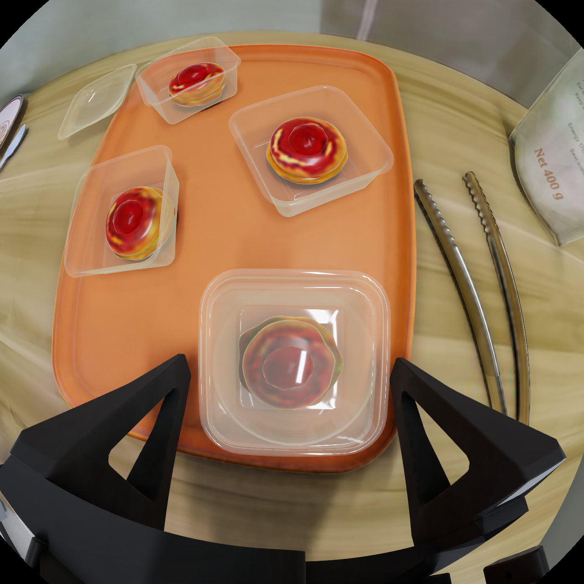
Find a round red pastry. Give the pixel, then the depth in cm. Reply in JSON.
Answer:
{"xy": [321, 143], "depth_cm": 11.9}

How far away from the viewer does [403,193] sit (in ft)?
0.427

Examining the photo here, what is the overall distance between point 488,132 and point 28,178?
17.19 inches

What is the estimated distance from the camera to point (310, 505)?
120 mm

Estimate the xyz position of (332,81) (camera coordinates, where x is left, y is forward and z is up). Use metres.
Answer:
(-0.031, 0.152, 0.159)

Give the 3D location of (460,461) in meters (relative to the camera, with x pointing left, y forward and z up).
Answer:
(-0.111, 0.122, -0.112)

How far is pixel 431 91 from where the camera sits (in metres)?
0.156

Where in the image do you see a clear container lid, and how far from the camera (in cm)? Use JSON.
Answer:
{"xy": [315, 346], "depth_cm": 8.5}

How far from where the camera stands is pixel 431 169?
145 millimetres

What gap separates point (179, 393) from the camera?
95 mm

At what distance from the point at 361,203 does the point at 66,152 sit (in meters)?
0.256

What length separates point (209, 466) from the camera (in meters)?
0.123

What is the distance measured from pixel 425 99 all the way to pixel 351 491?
288mm

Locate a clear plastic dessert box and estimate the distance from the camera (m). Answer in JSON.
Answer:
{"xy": [155, 72], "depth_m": 0.134}

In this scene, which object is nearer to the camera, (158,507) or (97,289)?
(158,507)

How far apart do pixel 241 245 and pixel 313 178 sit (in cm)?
5.3

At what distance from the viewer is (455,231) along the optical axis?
14.0 centimetres

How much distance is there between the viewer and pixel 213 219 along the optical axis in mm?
138

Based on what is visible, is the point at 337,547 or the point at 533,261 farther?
the point at 533,261
